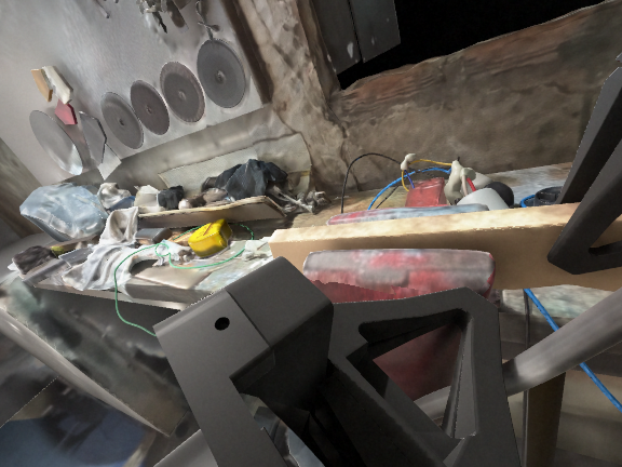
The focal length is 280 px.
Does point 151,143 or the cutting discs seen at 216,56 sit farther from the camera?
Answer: point 151,143
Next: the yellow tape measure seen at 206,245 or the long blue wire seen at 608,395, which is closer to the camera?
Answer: the long blue wire
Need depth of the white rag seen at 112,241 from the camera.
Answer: 64.8 centimetres
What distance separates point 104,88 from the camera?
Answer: 66.7 centimetres
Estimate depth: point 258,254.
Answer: 44.5 centimetres
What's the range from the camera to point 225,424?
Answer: 3.6 centimetres
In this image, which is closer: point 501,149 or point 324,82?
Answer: point 501,149
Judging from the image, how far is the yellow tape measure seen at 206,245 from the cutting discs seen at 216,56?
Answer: 33.2 centimetres
